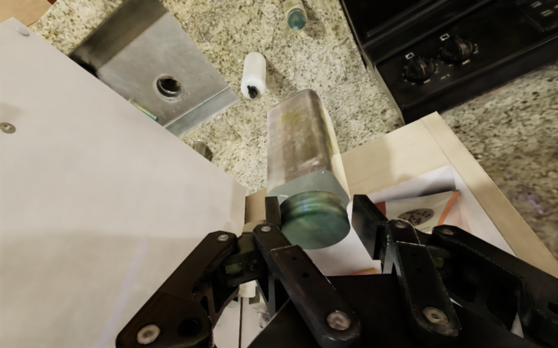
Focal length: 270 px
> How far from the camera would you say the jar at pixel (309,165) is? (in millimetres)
Close to 164 mm.
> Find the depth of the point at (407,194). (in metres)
0.266 m.
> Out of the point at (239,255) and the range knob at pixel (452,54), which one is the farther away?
The range knob at pixel (452,54).
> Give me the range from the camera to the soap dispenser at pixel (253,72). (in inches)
It's roughly 27.2 in from the lens.
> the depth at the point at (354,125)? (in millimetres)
It's about 737 mm away.
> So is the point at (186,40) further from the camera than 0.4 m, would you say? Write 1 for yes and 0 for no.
1
